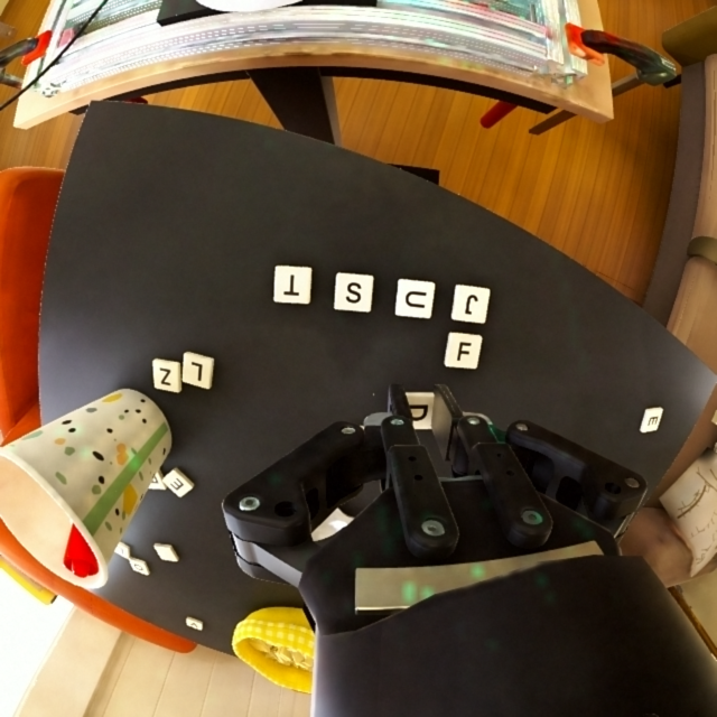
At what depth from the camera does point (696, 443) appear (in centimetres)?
76.5

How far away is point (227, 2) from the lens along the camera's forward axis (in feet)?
0.463

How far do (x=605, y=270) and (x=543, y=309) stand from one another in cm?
121.8

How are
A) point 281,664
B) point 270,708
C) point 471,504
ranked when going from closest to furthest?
point 471,504, point 281,664, point 270,708

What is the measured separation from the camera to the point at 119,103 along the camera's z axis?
0.143 meters

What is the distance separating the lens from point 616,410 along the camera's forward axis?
0.206 meters

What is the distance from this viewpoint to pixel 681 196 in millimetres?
726

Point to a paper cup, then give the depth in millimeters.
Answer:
[109,483], 133 millimeters

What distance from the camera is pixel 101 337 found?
191 mm

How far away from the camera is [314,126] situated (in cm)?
41.5

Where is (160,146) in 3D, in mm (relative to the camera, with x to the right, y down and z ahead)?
(-115, -124, 155)

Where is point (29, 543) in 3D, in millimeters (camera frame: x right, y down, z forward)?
(-189, 107, 117)

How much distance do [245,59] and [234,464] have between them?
1.029 ft

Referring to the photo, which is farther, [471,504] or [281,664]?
[281,664]

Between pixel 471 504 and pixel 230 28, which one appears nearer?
pixel 471 504

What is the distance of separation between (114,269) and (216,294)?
7.6cm

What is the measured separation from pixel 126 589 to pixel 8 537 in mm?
424

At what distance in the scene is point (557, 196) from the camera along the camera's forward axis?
97.2cm
